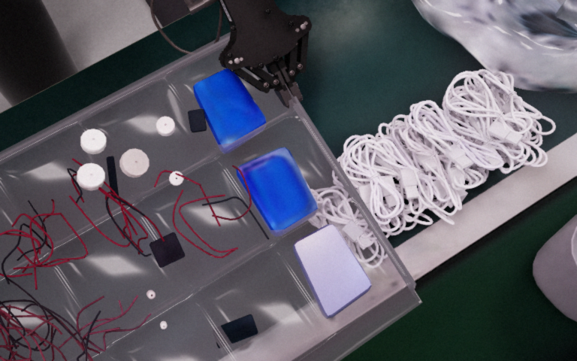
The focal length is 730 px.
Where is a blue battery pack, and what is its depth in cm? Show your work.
Pixel: (287, 184)
Opposite edges: (260, 155), (295, 222)
Size in pixels = sqrt((295 - 260)^2 + (222 - 155)^2) = 76 px
Actual size: about 7.2 cm
Distance = focal length * actual size / size in pixels = 730 * 7.2 / 76 = 69.2 cm
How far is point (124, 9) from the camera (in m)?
1.349
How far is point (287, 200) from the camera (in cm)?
67.2
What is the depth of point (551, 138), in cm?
80.0
